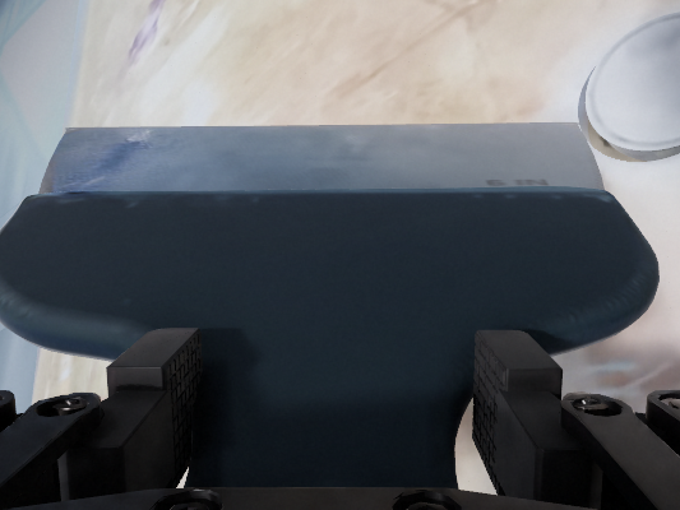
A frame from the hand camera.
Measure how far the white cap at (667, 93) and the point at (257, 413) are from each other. 0.178 m.
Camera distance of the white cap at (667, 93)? 0.199 m.
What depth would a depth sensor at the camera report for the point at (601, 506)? 0.068 m.
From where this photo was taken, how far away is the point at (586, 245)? 0.130 m.
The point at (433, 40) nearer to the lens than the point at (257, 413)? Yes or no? No.
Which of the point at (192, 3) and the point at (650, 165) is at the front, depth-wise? The point at (650, 165).
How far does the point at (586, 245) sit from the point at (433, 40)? 0.178 m.
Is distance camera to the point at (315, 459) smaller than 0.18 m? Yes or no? Yes.
